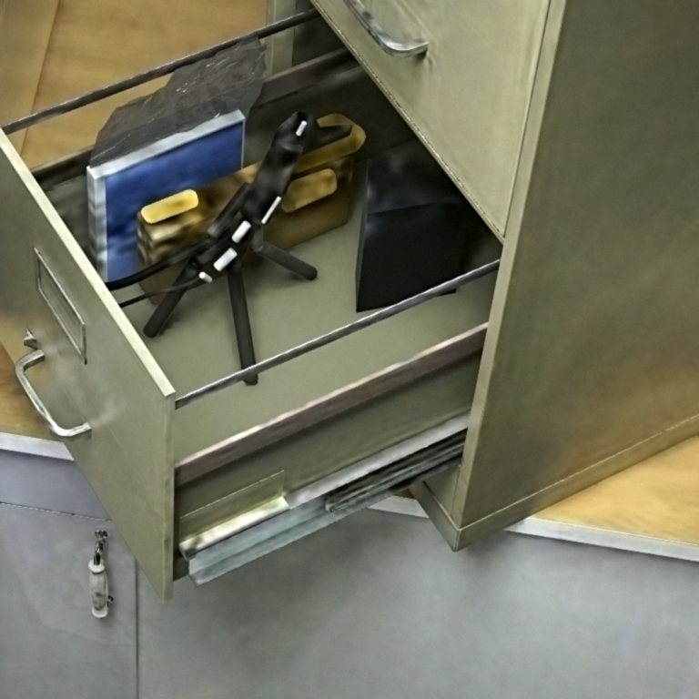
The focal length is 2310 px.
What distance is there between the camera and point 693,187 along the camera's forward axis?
1858 millimetres

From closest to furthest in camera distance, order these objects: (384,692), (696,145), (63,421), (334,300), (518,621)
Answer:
(696,145)
(63,421)
(334,300)
(518,621)
(384,692)

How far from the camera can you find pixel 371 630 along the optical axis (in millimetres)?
2413

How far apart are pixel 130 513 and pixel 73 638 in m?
0.65

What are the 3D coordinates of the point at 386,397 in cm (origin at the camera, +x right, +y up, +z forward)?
(3.0, -3.9, 190.4)

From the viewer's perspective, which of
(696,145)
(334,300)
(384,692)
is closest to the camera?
(696,145)

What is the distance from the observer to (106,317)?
1.75 m

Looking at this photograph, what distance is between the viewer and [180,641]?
2490 millimetres

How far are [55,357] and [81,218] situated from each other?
0.18 meters

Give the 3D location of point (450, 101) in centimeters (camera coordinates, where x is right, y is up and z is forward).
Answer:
(7.7, 19.1, 177.6)

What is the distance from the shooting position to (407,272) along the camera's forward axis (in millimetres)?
2093

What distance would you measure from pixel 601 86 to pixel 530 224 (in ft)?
0.46

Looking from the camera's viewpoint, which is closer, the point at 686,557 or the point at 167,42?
the point at 686,557

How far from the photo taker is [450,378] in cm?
193.8

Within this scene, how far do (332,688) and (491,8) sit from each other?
1.07 meters

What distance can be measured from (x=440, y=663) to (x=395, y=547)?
0.22 m

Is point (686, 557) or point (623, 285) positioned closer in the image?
point (623, 285)

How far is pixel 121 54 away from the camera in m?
2.47

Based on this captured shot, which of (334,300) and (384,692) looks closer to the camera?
(334,300)

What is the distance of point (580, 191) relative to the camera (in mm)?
1764

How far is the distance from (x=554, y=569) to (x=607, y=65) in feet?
2.44

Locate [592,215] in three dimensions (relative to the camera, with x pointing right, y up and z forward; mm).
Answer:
(190, 105, 1802)

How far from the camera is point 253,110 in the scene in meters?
2.08
